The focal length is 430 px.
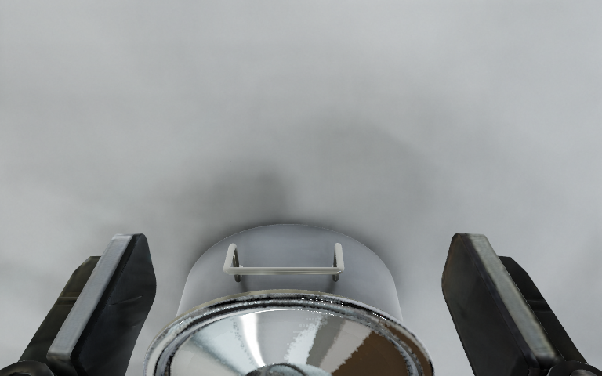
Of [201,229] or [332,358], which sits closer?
[332,358]

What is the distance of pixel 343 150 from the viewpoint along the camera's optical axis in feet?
0.45

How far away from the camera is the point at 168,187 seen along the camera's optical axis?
0.484ft

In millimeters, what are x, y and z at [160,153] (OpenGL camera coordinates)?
(-46, 11, -140)

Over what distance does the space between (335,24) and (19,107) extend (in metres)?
0.10

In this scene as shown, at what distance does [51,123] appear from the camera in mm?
133

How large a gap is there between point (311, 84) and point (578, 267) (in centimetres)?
13.0

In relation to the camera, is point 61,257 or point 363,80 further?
point 61,257

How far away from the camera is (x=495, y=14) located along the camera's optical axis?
11.4cm

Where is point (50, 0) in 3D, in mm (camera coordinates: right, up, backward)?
(-66, 49, -113)

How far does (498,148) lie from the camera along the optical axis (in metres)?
0.14

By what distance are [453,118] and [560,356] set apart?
75mm

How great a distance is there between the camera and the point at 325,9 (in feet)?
0.37

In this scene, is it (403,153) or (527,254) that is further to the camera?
(527,254)

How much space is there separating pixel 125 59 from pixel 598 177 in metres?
0.15

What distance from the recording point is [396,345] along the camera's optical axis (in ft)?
0.45

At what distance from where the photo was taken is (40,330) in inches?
3.38

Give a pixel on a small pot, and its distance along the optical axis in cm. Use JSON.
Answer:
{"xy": [243, 262], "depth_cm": 14.3}
